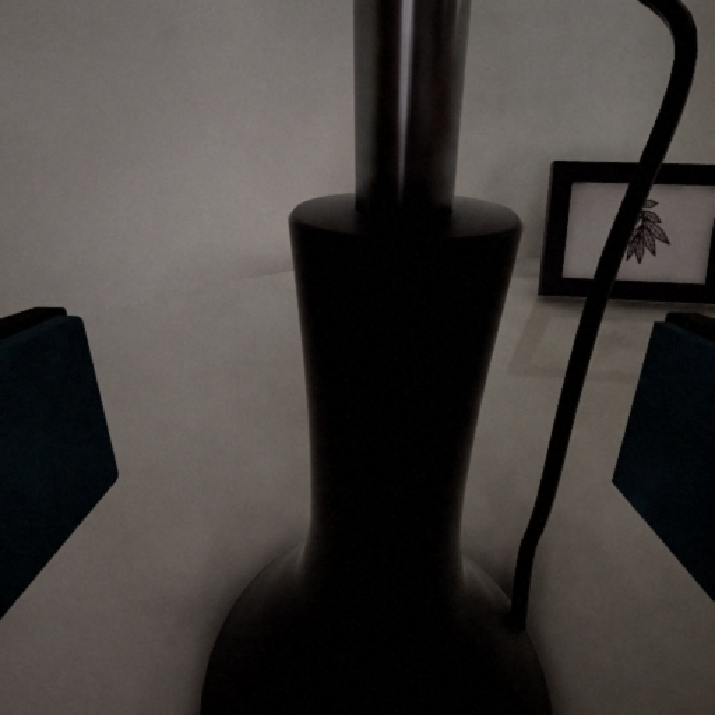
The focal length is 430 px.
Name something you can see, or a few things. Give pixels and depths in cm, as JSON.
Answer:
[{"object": "table lamp", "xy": [383, 367], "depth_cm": 6.0}]

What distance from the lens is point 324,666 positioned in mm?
96

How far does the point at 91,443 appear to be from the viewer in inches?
2.58

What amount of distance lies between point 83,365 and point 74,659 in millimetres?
128

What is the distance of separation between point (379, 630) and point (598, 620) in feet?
0.339

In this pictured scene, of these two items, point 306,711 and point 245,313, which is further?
point 245,313

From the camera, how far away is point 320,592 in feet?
0.308

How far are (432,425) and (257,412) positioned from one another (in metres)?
0.193

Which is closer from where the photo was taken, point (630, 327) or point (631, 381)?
point (631, 381)

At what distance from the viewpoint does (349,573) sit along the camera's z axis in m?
0.086

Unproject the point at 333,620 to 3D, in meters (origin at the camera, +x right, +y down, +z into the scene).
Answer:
(-0.005, 0.056, 0.093)

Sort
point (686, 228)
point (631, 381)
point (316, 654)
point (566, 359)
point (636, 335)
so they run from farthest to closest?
point (686, 228) > point (636, 335) > point (566, 359) > point (631, 381) > point (316, 654)

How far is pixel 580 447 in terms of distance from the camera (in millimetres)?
224

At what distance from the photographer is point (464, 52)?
0.053 meters

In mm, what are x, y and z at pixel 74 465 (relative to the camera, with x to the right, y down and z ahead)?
(-40, 15, 62)

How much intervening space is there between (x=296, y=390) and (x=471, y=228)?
0.220m

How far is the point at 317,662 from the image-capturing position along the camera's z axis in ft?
0.317

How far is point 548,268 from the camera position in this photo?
390 millimetres
